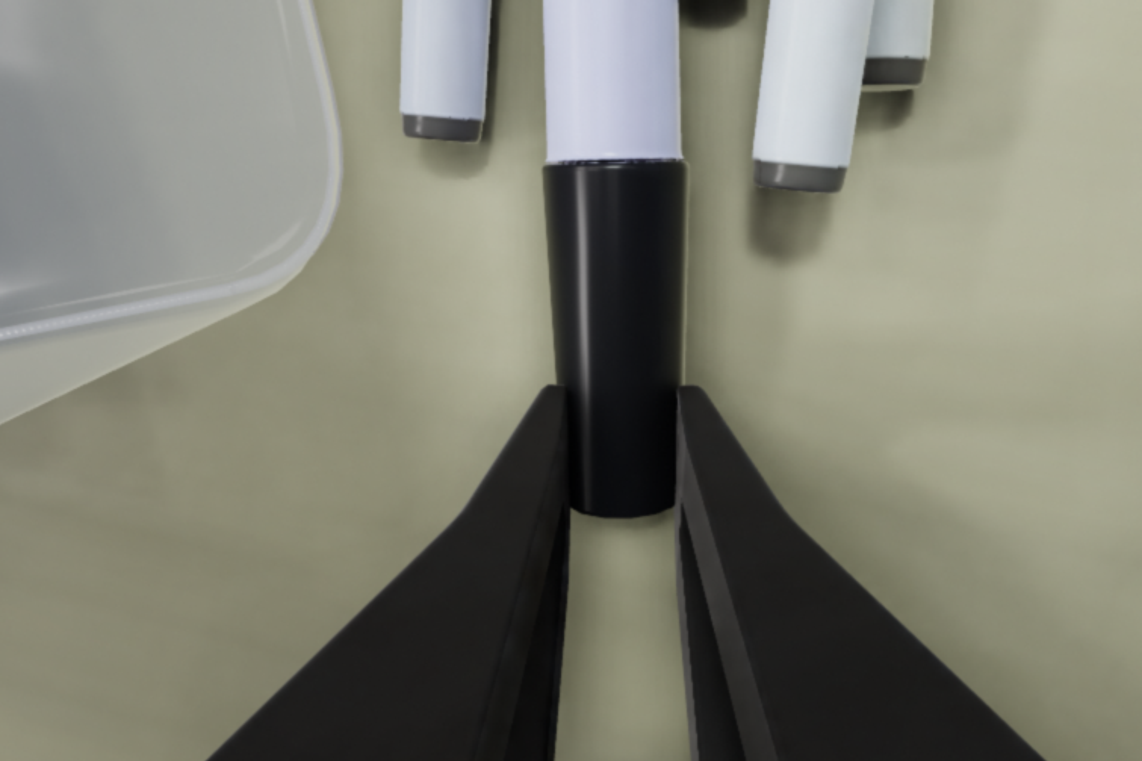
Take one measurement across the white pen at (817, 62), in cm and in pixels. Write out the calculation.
Physical span: about 1.0 cm
Edge pixels: (763, 56), (863, 67)
Span in pixels = sqrt((863 - 763)^2 + (67 - 56)^2) = 101 px
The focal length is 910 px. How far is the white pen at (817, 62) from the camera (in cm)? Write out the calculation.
Depth = focal length * physical span / span in pixels = 910 * 1.0 / 101 = 9.0 cm
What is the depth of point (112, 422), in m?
0.146
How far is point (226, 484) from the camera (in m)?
0.144
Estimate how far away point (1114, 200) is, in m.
0.109
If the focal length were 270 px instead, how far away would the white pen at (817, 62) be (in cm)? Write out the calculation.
Depth = focal length * physical span / span in pixels = 270 * 1.0 / 101 = 2.7 cm
